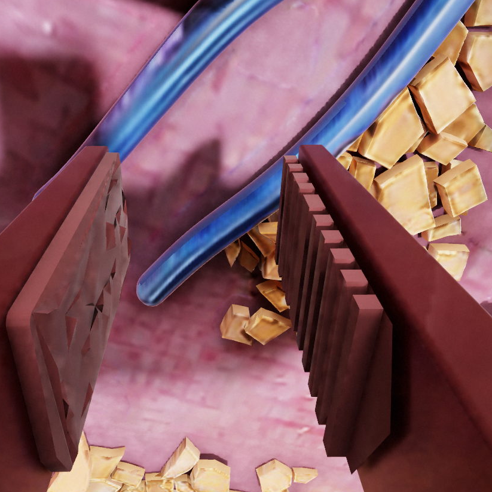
> For alignment with the blue handled pliers located at x=364, y=94, is a rightward move of the end effector required? Return a boolean.
true
> Is 6 cm more than the distance from the fingertips to the tan fragment located at x=490, y=141? Return a boolean.
false
> How far should the hand move laterally to line up with the rough fragment located at x=162, y=491? Tell me briefly.
Best guess: 1.8 cm to the left.
> Is the gripper to the left of point x=156, y=90 in the image? Return a boolean.
false
> Tell me how to nudge the arm so it's aiming right at point x=272, y=293. Reply in plain English.
2.3 cm to the right and 5.5 cm down in the gripper frame.
> remaining fingertip advance to the rough fragment located at x=162, y=491? Tell me briefly.
About 4.1 cm.
